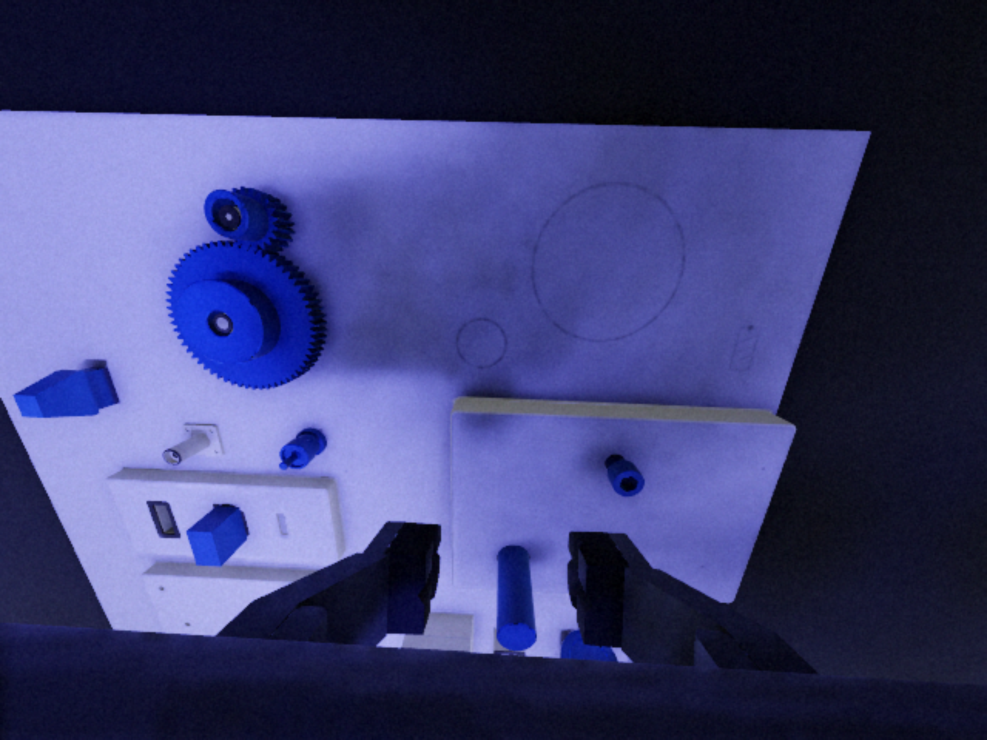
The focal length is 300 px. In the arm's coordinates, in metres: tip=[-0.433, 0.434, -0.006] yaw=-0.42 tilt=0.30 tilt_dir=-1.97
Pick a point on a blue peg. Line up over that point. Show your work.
Blue peg: pixel (515, 569)
Spot straight below the gripper: (503, 447)
Error right in the image ≈ 0.008 m
Error up in the image ≈ -0.057 m
Image right, in the arm's axes = (cos(yaw), sin(yaw)) = (cos(-0.42), sin(-0.42)) = (0.913, -0.408)
Image up, in the arm's axes = (-sin(yaw), cos(yaw)) = (0.408, 0.913)
Move = error right × image right + error up × image up = 0.008 × (0.913, -0.408) + (-0.057) × (0.408, 0.913) = (-0.016, -0.055) m
Goal = tip + move = (-0.433, 0.434) + (-0.016, -0.055) = (-0.449, 0.379) m
Length of the move = √((-0.016)² + (-0.055)²) = 0.057 m
Lined up already (within 0.02 m)? 0.057 ≥ 0.02, so no
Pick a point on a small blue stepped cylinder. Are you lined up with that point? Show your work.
Small blue stepped cylinder: pixel (296, 460)
Spot straight below the gripper: (503, 447)
Error right in the image ≈ -0.097 m
Error up in the image ≈ -0.011 m
Image right, in the arm's axes = (cos(yaw), sin(yaw)) = (cos(-0.42), sin(-0.42)) = (0.913, -0.408)
Image up, in the arm's axes = (-sin(yaw), cos(yaw)) = (0.408, 0.913)
Move = error right × image right + error up × image up = -0.097 × (0.913, -0.408) + (-0.011) × (0.408, 0.913) = (-0.093, 0.030) m
Goal = tip + move = (-0.433, 0.434) + (-0.093, 0.030) = (-0.526, 0.464) m
Length of the move = √((-0.093)² + 0.030²) = 0.098 m
Lined up (within 0.02 m)? 0.098 ≥ 0.02, so no
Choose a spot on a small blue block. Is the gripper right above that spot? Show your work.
Small blue block: pixel (93, 395)
Spot straight below the gripper: (503, 447)
Error right in the image ≈ -0.193 m
Error up in the image ≈ 0.015 m
Image right, in the arm's axes = (cos(yaw), sin(yaw)) = (cos(-0.42), sin(-0.42)) = (0.913, -0.408)
Image up, in the arm's axes = (-sin(yaw), cos(yaw)) = (0.408, 0.913)
Move = error right × image right + error up × image up = -0.193 × (0.913, -0.408) + 0.015 × (0.408, 0.913) = (-0.170, 0.092) m
Goal = tip + move = (-0.433, 0.434) + (-0.170, 0.092) = (-0.603, 0.526) m
Length of the move = √((-0.170)² + 0.092²) = 0.193 m
Lined up (within 0.02 m)? 0.193 ≥ 0.02, so no
